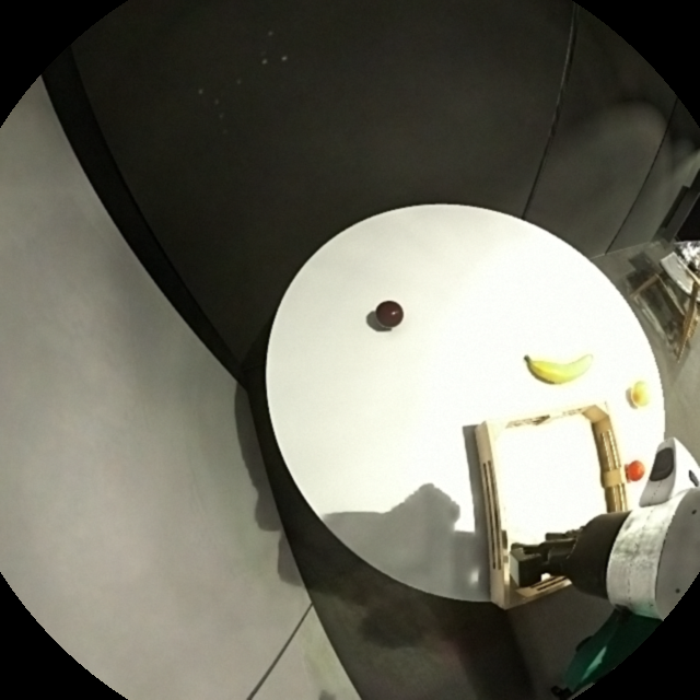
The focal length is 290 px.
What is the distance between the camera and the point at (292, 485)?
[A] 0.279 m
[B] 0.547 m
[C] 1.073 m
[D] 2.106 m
C

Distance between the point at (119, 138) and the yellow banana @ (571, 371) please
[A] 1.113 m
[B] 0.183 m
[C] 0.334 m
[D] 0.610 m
A

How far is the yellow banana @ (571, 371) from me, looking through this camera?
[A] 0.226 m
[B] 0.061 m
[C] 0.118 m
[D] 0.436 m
D

